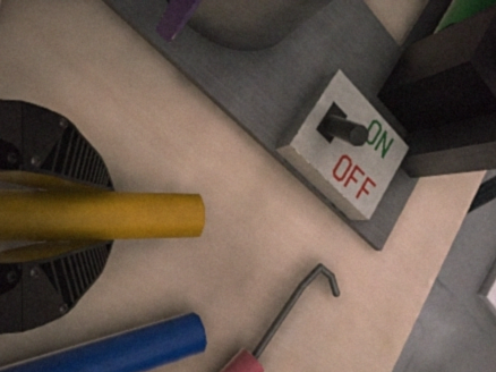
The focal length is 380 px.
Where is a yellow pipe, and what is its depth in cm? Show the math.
Position in the image: (129, 217)
Edge pixels: (79, 190), (79, 240)
Apparent span = 240 − 190 = 50 px
Real span ≈ 2.2 cm
Depth = focal length × real span ÷ apparent span = 380 × 2.2 ÷ 50 = 16.7 cm
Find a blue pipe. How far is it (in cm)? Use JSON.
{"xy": [150, 340], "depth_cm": 19.7}
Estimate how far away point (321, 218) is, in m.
0.27
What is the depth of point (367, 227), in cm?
27.9
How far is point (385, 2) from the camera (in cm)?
29.5
